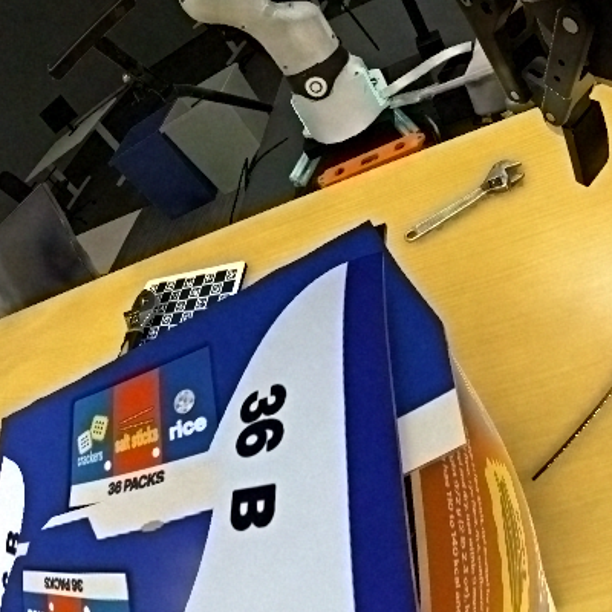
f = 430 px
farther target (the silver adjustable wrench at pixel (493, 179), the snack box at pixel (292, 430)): The silver adjustable wrench
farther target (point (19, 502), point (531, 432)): Point (531, 432)
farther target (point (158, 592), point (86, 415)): Point (86, 415)
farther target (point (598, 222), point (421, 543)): Point (598, 222)
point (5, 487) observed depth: 18.0 centimeters
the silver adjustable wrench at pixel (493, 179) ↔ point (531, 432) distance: 26.2 centimeters
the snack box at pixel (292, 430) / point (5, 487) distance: 18.0 centimeters
